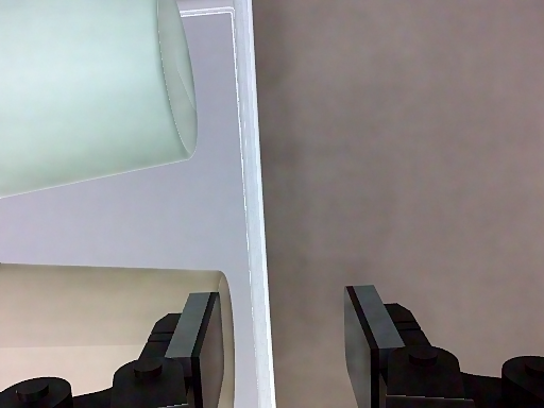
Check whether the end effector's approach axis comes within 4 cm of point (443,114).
nope
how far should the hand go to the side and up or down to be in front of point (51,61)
It needs 7.0 cm left and 6.3 cm up.
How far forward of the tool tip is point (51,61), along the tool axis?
It's 6.1 cm.
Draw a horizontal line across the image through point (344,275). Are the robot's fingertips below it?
Yep.
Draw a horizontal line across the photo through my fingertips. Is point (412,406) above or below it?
In the photo, point (412,406) is below the fingertips.
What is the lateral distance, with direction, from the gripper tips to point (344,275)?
2.8 cm right, approximately.
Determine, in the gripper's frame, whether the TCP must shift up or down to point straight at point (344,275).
It's down in the gripper's frame.
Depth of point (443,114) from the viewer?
Roughly 25.5 cm from the viewpoint.
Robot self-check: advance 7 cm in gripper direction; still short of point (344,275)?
yep
